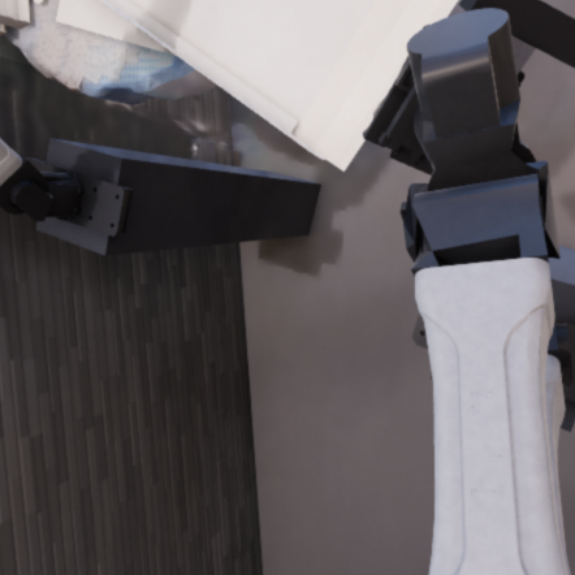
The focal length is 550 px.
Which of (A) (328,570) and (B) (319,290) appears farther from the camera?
(A) (328,570)

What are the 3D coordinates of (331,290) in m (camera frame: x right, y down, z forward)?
(0.116, 0.007, 1.469)

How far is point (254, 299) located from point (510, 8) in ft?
4.131

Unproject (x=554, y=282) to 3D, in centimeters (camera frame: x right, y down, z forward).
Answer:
(26.0, -0.5, 54.2)

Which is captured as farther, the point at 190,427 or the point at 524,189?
the point at 190,427

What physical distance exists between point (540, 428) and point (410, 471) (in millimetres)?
1289

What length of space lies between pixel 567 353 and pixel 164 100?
1082 millimetres

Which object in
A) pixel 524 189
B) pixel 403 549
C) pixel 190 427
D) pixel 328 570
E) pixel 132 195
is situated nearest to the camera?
pixel 524 189

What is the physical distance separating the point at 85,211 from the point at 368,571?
1.270 m

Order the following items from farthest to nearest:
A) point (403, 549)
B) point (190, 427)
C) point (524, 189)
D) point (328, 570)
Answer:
point (328, 570)
point (403, 549)
point (190, 427)
point (524, 189)

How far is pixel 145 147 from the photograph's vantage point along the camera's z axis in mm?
1184

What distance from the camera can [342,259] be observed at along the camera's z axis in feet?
4.740

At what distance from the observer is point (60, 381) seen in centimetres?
96.9

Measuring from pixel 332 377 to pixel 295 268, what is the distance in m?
0.312

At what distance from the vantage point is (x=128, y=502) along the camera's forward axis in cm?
113.0

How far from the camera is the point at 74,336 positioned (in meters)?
1.000

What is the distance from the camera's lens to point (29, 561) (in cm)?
91.1

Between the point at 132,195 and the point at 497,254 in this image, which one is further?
the point at 132,195

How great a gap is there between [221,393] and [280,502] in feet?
1.318

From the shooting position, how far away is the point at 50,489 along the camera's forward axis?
0.949 m

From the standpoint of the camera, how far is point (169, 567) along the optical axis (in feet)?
4.119

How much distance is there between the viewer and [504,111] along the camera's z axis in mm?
314

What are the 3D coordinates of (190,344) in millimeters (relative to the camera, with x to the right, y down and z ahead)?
(-237, 137, 1337)
